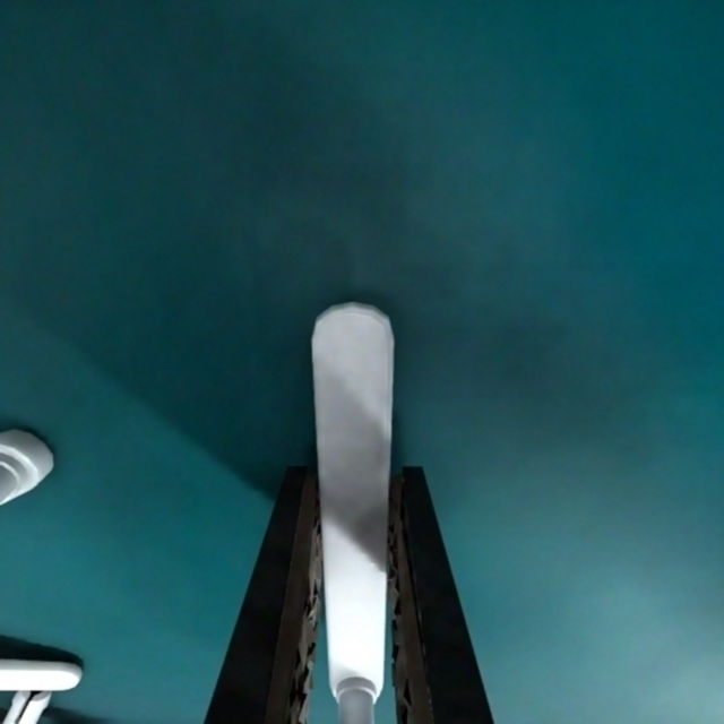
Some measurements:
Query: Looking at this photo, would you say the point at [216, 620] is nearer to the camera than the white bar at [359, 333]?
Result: No.
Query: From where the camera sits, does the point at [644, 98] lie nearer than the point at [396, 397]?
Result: Yes.
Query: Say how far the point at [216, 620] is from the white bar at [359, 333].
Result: 4.0 inches.
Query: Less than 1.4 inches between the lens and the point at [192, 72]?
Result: No.
